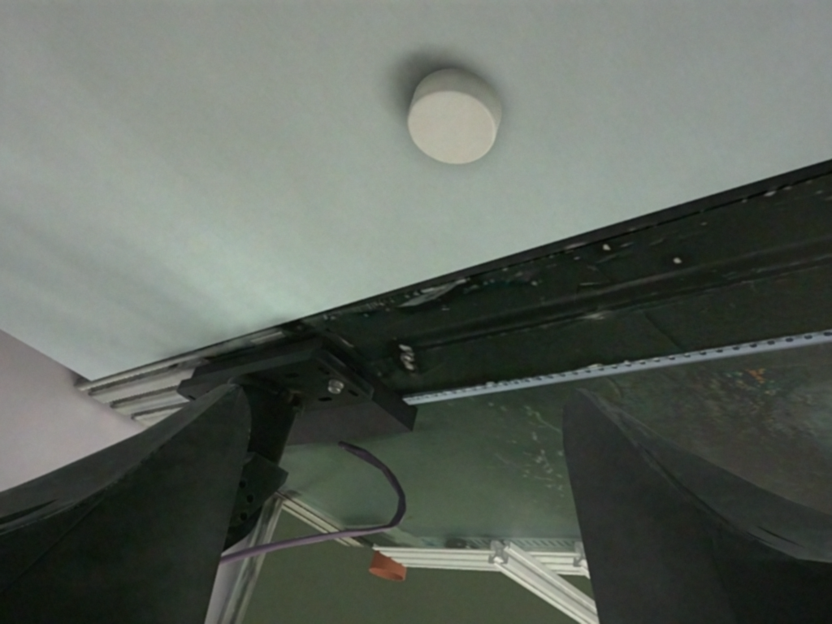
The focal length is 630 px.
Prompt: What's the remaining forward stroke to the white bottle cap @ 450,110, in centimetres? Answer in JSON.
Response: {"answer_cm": 17.5}

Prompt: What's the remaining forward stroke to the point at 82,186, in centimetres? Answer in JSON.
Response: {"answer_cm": 25.2}

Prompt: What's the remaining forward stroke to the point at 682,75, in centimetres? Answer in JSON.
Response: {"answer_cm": 16.9}

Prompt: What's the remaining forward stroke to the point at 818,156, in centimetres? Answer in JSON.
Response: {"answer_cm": 15.7}

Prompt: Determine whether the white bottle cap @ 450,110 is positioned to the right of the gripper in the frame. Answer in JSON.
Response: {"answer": true}

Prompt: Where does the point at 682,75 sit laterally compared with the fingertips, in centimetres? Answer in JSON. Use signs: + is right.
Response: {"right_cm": 11.2}

